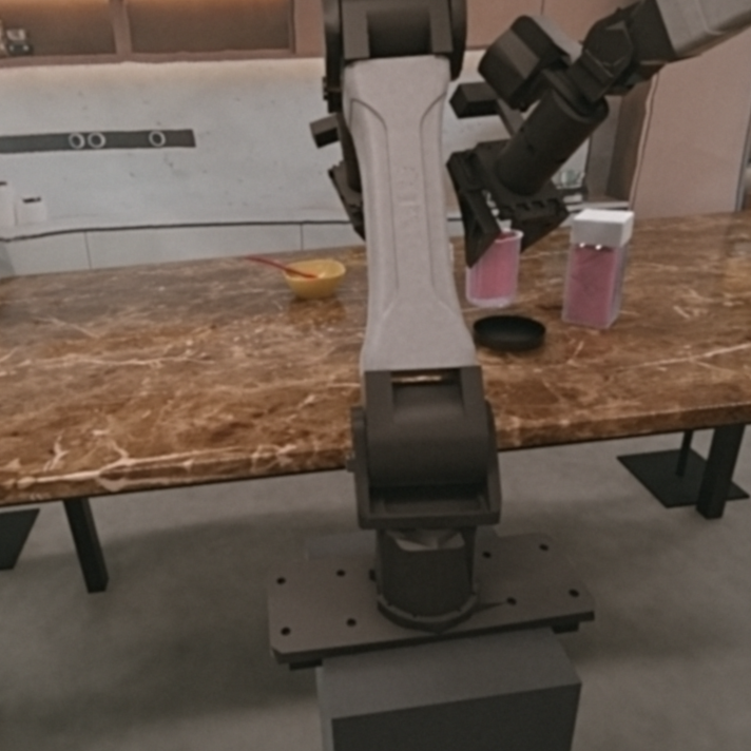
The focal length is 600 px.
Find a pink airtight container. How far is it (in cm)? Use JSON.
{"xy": [589, 269], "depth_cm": 74.0}
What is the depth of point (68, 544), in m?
1.54
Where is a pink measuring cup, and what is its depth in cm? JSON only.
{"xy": [482, 282], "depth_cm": 68.6}
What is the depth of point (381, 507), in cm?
35.1
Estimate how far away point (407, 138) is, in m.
0.36
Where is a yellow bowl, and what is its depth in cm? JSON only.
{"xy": [324, 268], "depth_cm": 98.0}
